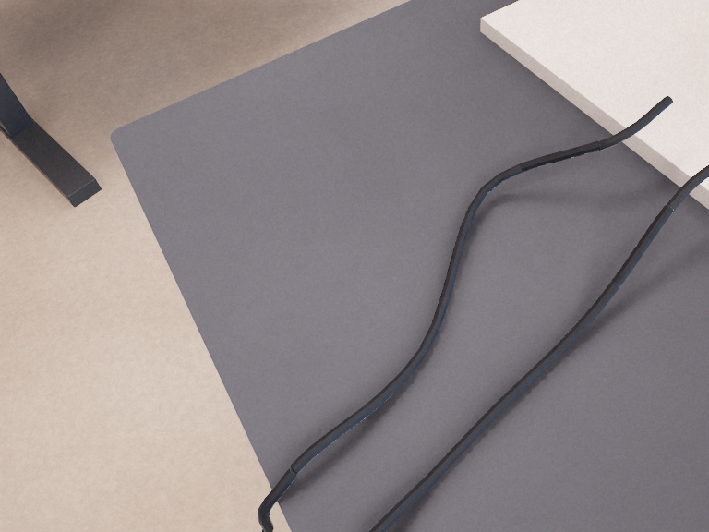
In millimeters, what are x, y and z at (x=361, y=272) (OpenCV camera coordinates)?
(3, 3, 309)

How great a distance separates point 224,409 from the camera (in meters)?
1.072

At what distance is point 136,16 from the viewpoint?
185.6 centimetres

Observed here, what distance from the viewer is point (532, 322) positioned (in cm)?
28.0

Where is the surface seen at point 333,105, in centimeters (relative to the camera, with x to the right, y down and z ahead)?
(-1.2, -9.4, 38.5)

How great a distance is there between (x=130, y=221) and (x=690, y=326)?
125.6cm

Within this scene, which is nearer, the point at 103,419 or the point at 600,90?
the point at 600,90

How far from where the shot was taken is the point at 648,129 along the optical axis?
32.5 centimetres

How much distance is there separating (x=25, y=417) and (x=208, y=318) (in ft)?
3.200

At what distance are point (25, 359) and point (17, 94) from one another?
847 millimetres

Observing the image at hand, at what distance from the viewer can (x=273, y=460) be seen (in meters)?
0.259

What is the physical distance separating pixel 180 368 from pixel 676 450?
99.0cm

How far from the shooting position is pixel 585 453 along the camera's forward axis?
0.244m

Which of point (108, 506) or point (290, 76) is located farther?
point (108, 506)

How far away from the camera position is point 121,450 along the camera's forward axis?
1054mm

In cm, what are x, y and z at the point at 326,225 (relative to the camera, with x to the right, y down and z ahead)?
(-1.4, -2.0, 32.9)

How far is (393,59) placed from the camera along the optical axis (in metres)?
0.404

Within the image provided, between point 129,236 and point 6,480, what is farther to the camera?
point 129,236

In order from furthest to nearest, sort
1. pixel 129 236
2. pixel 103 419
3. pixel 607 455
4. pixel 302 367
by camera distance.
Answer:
1. pixel 129 236
2. pixel 103 419
3. pixel 302 367
4. pixel 607 455

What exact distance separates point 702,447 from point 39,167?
4.912 ft

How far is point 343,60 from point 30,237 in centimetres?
118.0

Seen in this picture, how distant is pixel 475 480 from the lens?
0.243 m

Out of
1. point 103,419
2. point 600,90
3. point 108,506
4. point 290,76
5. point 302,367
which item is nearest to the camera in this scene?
point 302,367
